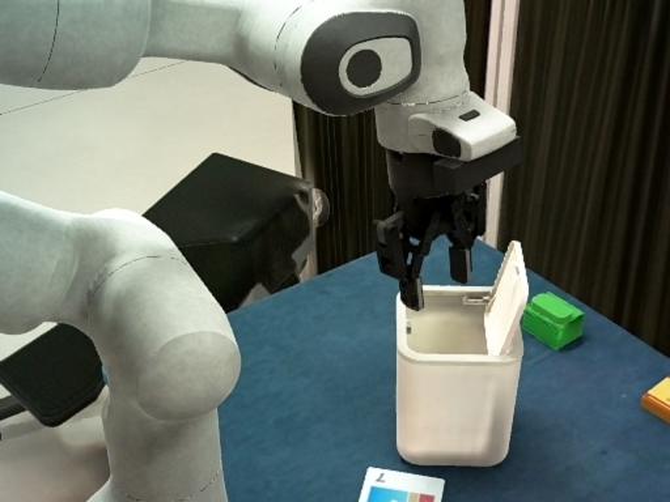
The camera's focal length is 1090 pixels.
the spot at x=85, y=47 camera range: 77.4 cm.
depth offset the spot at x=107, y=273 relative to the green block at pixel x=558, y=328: -48.5 cm.
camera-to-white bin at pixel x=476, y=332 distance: 133.0 cm.
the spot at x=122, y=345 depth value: 89.9 cm.
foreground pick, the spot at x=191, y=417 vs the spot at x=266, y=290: The spot at x=191, y=417.
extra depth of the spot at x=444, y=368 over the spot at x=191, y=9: 25.5 cm.
